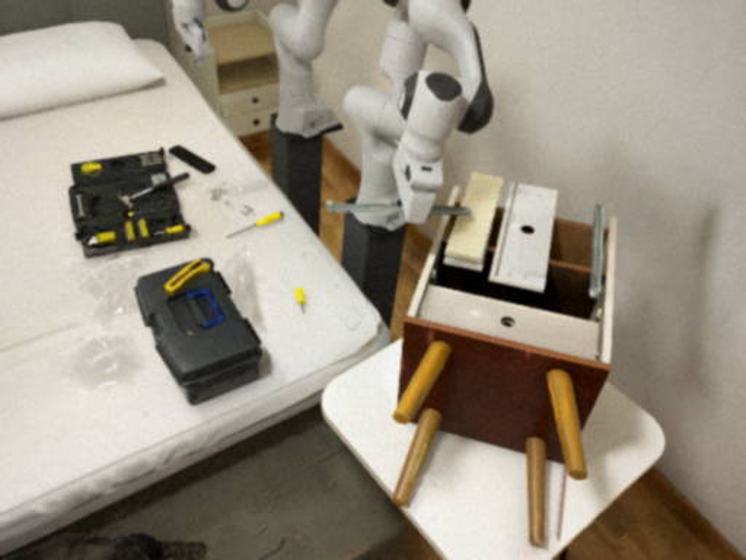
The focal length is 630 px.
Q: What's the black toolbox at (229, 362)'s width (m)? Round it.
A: 0.2
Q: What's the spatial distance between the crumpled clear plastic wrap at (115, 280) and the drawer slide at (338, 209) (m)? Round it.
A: 0.8
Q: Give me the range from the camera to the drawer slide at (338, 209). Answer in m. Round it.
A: 1.3
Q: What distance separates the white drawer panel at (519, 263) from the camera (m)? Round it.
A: 1.3
